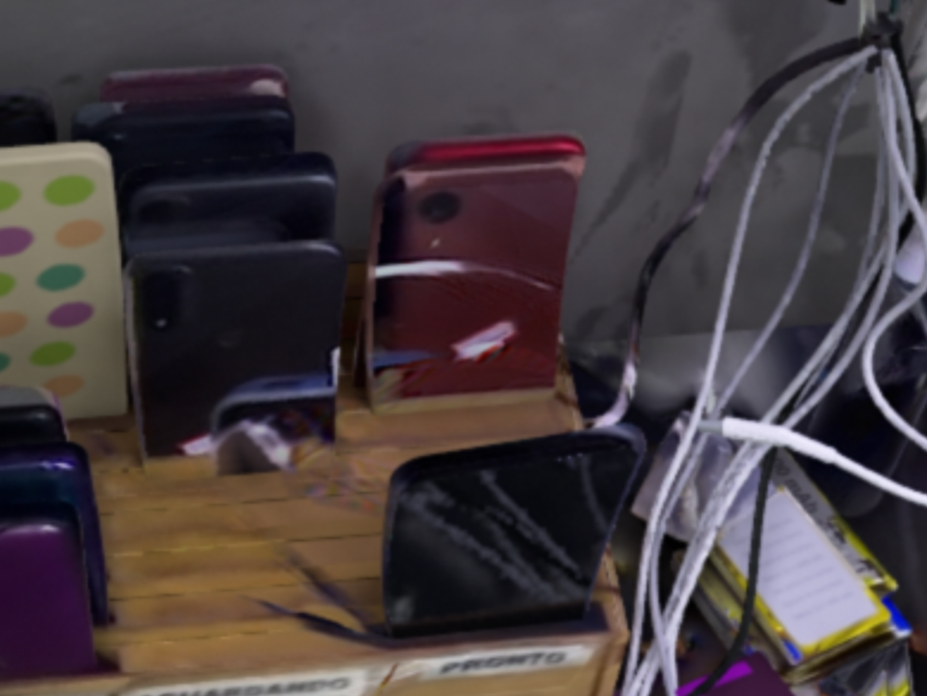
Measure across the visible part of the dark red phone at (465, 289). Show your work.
Actual size ≈ 7.6 cm
Endpoints: (366, 289), (563, 289)
Size in pixels = 563 − 366 = 197 px
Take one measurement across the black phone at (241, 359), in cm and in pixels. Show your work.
Actual size ≈ 7.6 cm
Endpoints: (131, 368), (339, 352)
Size in pixels = √((339 − 131)² + (368 − 352)²) = 209 px
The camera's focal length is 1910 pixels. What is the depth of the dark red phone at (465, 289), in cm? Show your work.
Distance from the camera = focal length × actual size ÷ size in pixels = 1910 × 7.6 ÷ 197 = 73.7 cm
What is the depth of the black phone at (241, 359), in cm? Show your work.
Distance from the camera = focal length × actual size ÷ size in pixels = 1910 × 7.6 ÷ 209 = 69.5 cm
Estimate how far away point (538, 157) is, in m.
0.68
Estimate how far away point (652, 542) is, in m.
0.76
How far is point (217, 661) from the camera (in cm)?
69.9
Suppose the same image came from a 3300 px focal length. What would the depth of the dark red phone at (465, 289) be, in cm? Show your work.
Distance from the camera = focal length × actual size ÷ size in pixels = 3300 × 7.6 ÷ 197 = 127.3 cm
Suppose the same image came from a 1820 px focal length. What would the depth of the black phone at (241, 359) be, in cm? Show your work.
Distance from the camera = focal length × actual size ÷ size in pixels = 1820 × 7.6 ÷ 209 = 66.2 cm
